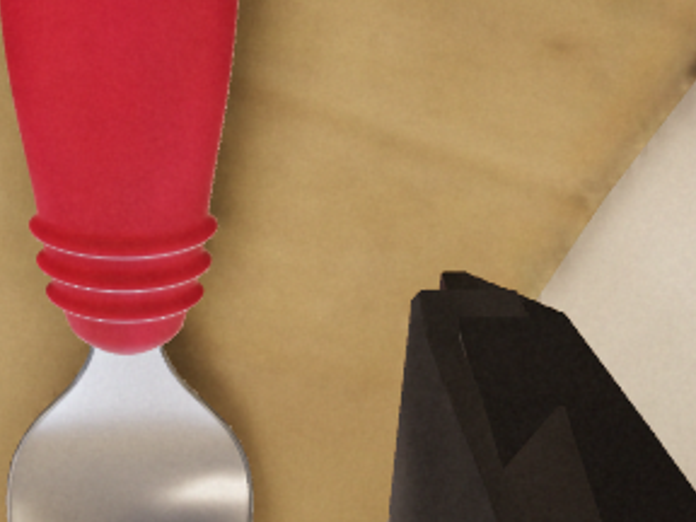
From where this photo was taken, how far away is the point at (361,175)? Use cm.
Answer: 17.4
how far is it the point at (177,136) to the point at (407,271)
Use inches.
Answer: 1.6
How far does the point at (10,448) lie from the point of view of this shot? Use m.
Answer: 0.189
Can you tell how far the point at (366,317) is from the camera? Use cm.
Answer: 18.5
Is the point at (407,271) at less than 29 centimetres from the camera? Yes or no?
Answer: Yes.
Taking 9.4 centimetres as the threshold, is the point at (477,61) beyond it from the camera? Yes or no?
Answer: Yes.
